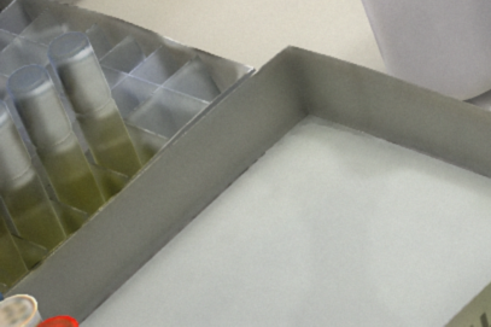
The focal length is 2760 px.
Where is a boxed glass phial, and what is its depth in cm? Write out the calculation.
Pixel: (103, 122)
Endpoints: (74, 115), (112, 99)
Span in the image = √((112 - 74)² + (115 - 99)²) = 41 px
True span ≈ 1.4 cm
Depth = focal length · true span / span in the image = 2760 · 1.4 / 41 = 94.2 cm
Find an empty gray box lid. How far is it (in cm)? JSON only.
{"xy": [290, 258], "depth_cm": 94.1}
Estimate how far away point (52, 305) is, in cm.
93.2
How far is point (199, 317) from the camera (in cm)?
92.9
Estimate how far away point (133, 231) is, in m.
0.95
